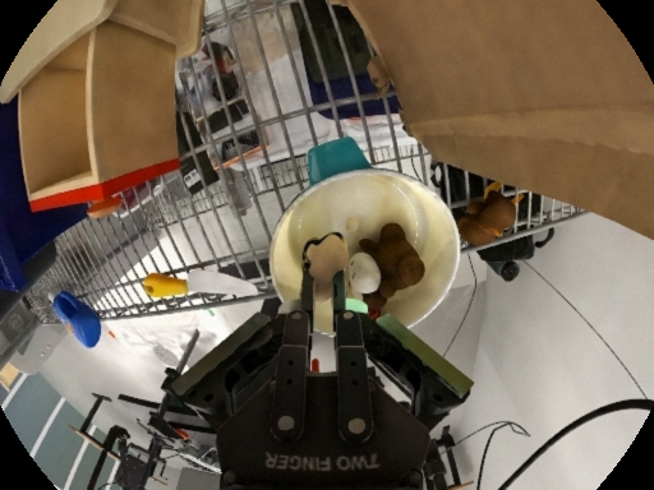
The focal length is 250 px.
- Range to the toy knife near (211, 280)? (in centimeters) Just the number.
= 22.5
- Estimate the true distance between the brown plush toy near (474, 223) and the surface at (468, 309). (in centimeters) Just the number.
= 124.8
- Where along the depth axis is the brown plush toy near (474, 223), counting from the camera? (in centimeters) Just the number.
= 18.4
- Distance between the blue toy bottle near (74, 310) and the pale beige toy near (314, 255) please
(in centimeters) Just the number.
= 40.0
- Which is closest to the camera between the blue toy bottle near (74, 310) and the pale beige toy near (314, 255)?
= pale beige toy
- For my depth test, please say which of the surface at (468, 309) and the surface at (77, 156) is the farther object.
= surface at (468, 309)
- The surface at (336, 258) — depth? (in centimeters) Just the number.
= 15.1
- Find which of the surface at (387, 320) and the surface at (178, 283) lies farther from the camera.
= surface at (178, 283)
